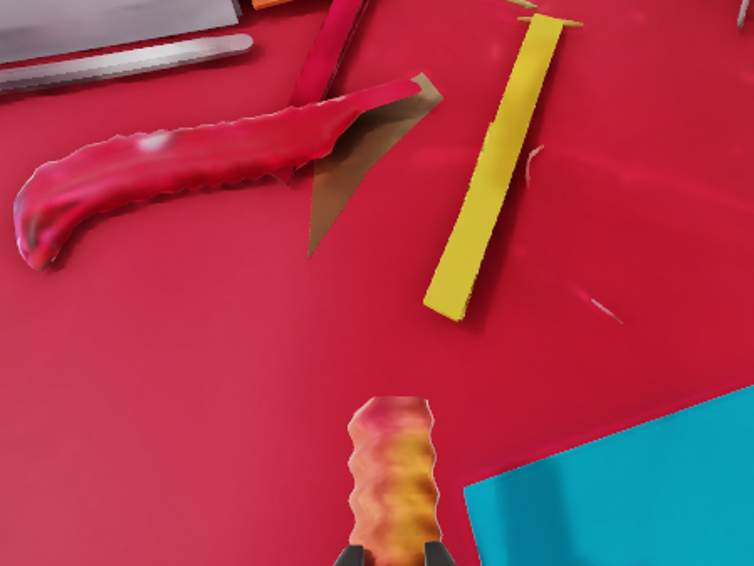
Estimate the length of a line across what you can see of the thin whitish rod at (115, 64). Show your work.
Physical size ≈ 8.1 cm
Endpoints: (28, 79), (253, 42)
Apparent size = √((253 − 28)² + (79 − 42)²) = 228 px
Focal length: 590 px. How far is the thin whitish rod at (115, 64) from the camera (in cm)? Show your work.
Distance = focal length × physical size / apparent size = 590 × 8.1 / 228 = 21.0 cm
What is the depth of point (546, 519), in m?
0.167
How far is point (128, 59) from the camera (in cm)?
22.1
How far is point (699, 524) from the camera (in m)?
0.169
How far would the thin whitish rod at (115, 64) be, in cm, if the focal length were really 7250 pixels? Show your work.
Distance = focal length × physical size / apparent size = 7250 × 8.1 / 228 = 257.6 cm
